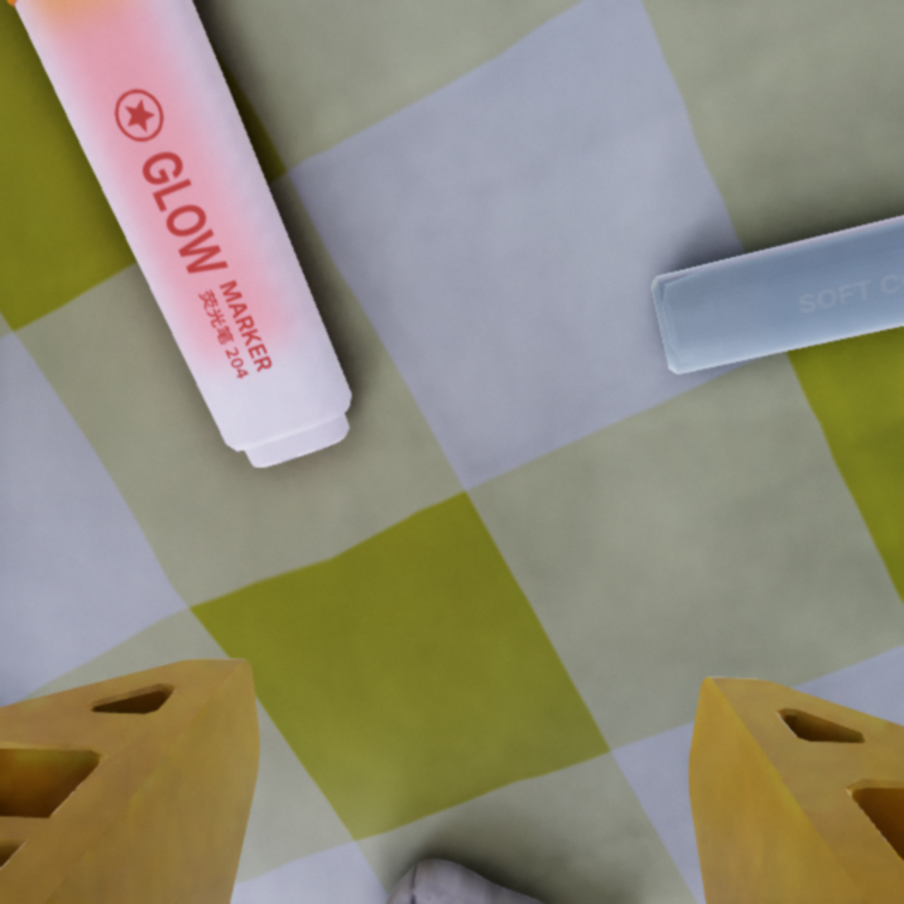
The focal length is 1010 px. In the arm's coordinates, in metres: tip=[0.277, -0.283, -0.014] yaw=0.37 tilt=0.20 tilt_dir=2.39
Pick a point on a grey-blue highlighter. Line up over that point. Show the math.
Grey-blue highlighter: pixel (705, 315)
Spot straight below the gripper: (518, 449)
Gap right in the image ≈ 0.026 m
Gap up in the image ≈ 0.025 m
Image right, in the arm's axes = (cos(yaw), sin(yaw)) = (cos(0.37), sin(0.37)) = (0.932, 0.362)
Image up, in the arm's axes = (-sin(yaw), cos(yaw)) = (-0.362, 0.932)
Move = gap right * image right + gap up * image up = 0.026 * (0.932, 0.362) + 0.025 * (-0.362, 0.932) = (0.015, 0.033) m
Goal = tip + move = (0.277, -0.283) + (0.015, 0.033) = (0.292, -0.250) m
Distance to move = sqrt(0.015^2 + 0.033^2) = 0.036 m
Lined up already (within 0.02 m)? 0.036 >= 0.02, so no
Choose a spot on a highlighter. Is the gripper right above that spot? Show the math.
Highlighter: pixel (112, 55)
Spot straight below the gripper: (518, 449)
Gap right in the image ≈ -0.058 m
Gap up in the image ≈ 0.059 m
Image right, in the arm's axes = (cos(yaw), sin(yaw)) = (cos(0.37), sin(0.37)) = (0.932, 0.362)
Image up, in the arm's axes = (-sin(yaw), cos(yaw)) = (-0.362, 0.932)
Move = gap right * image right + gap up * image up = -0.058 * (0.932, 0.362) + 0.059 * (-0.362, 0.932) = (-0.075, 0.034) m
Goal = tip + move = (0.277, -0.283) + (-0.075, 0.034) = (0.202, -0.249) m
Distance to move = sqrt((-0.075)^2 + 0.034^2) = 0.082 m
Lined up (within 0.02 m)? 0.082 >= 0.02, so no
